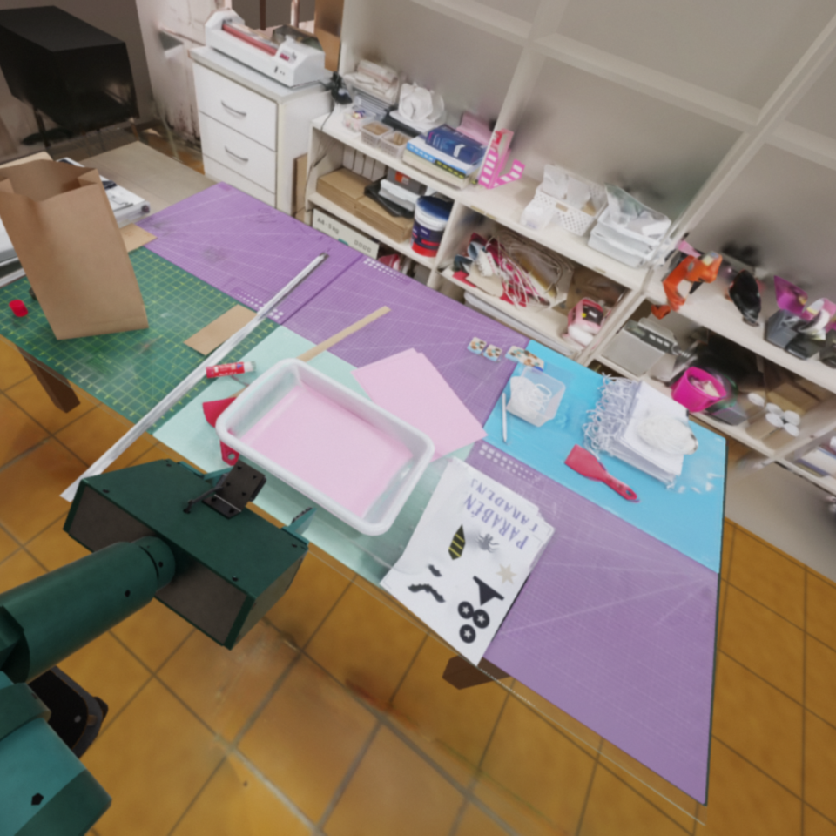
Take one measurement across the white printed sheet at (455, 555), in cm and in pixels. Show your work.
Actual size ≈ 23.8 cm
Edge pixels: (413, 531), (519, 592)
Size in the image = √((519 - 413)² + (592 - 531)²) = 122 px
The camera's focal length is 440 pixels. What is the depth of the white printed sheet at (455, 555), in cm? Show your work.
Depth = focal length · actual size / size in the image = 440 · 23.8 / 122 = 85.8 cm
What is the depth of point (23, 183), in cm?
84.1
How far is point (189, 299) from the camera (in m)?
1.201
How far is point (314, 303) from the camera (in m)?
1.277
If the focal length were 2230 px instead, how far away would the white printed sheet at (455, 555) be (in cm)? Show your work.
Depth = focal length · actual size / size in the image = 2230 · 23.8 / 122 = 435.0 cm
